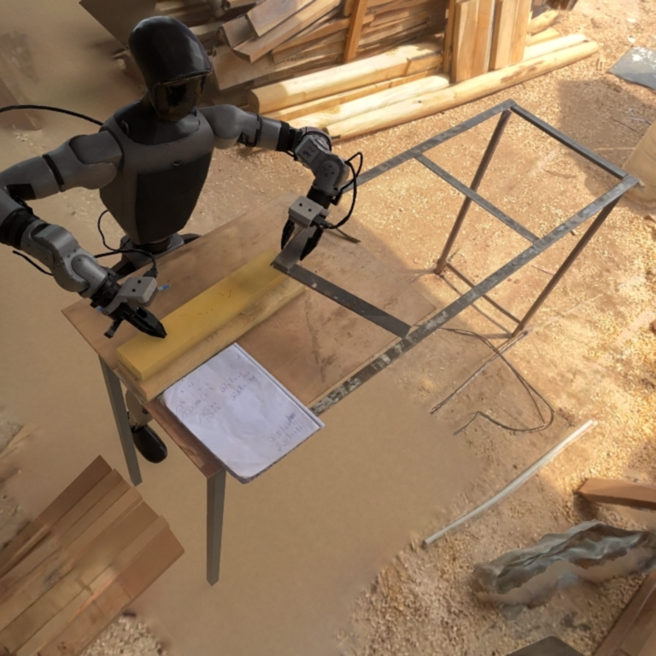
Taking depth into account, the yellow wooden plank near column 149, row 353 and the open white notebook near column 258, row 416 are 22.2 centimeters apart.
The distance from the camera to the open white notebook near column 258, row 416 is 101.9 centimeters.
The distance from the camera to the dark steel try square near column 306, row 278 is 111.8 centimeters.
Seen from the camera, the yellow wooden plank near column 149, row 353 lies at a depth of 100.3 centimeters.
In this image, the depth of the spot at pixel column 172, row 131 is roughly 106.6 centimeters.
